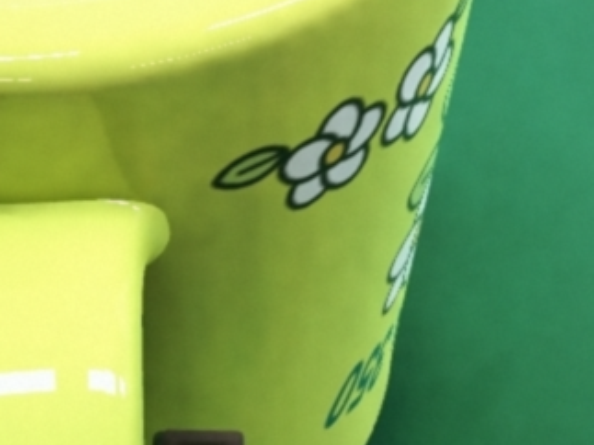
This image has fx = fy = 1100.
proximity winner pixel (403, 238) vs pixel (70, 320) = Pixel (70, 320).
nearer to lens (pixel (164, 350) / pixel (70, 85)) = Pixel (70, 85).
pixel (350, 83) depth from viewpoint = 0.084 m.
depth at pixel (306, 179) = 0.090 m.
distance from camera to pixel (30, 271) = 0.075 m.
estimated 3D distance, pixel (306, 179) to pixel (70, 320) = 0.025 m.
